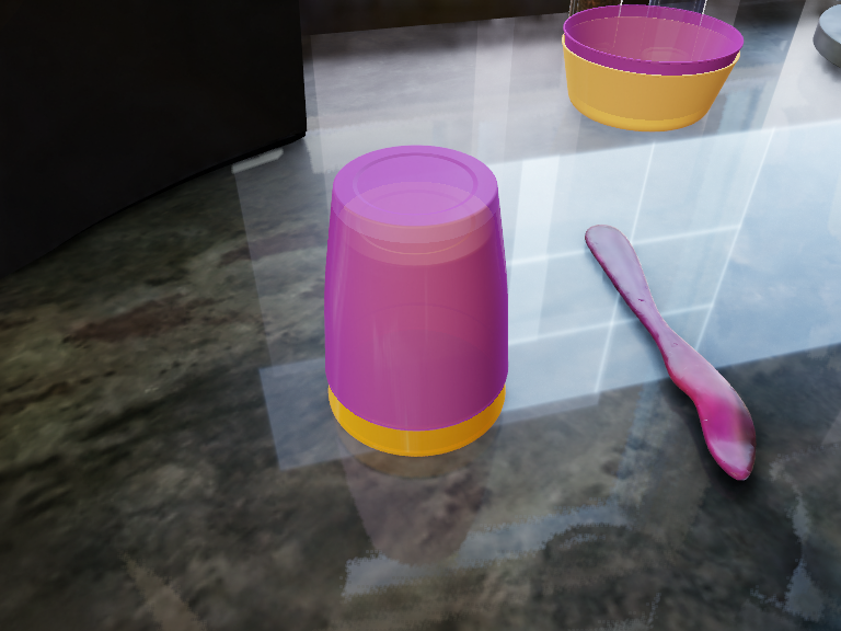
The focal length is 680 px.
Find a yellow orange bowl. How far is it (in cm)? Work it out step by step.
Pixel: (658, 113)
Edge pixels: (566, 79), (718, 94)
Size in pixels = sqrt((718 - 566)^2 + (94 - 79)^2) = 153 px
Physical size: about 10.1 cm
Depth = focal length * physical size / size in pixels = 680 * 10.1 / 153 = 44.9 cm
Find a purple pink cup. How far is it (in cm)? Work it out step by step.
Pixel: (431, 357)
Edge pixels: (416, 144), (416, 430)
Size in pixels = 430 - 144 = 286 px
Physical size: about 10.3 cm
Depth = focal length * physical size / size in pixels = 680 * 10.3 / 286 = 24.5 cm
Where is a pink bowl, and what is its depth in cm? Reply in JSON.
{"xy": [663, 27], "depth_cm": 52.0}
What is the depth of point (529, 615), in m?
0.216
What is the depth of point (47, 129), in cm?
38.8
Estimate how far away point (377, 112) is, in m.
0.504
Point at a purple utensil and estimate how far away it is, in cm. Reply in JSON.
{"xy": [725, 428], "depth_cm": 26.6}
